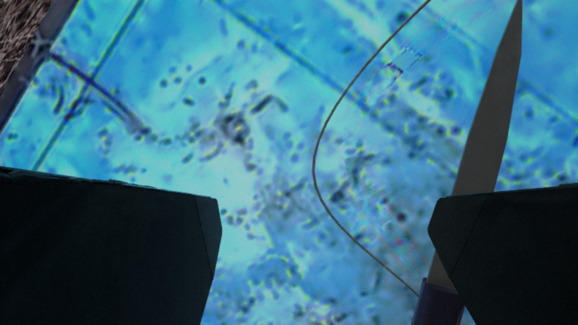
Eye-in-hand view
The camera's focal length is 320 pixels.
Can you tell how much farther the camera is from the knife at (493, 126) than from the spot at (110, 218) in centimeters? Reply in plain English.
Around 10.2 centimeters deeper.
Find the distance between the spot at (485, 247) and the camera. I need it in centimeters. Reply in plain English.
It's 6.0 centimeters away.
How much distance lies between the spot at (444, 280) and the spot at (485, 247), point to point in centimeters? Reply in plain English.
Best guess: 9.9 centimeters.
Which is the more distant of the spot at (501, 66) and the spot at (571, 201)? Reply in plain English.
It would be the spot at (501, 66).
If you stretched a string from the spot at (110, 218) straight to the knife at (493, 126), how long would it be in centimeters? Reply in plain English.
Roughly 14.8 centimeters in a straight line.
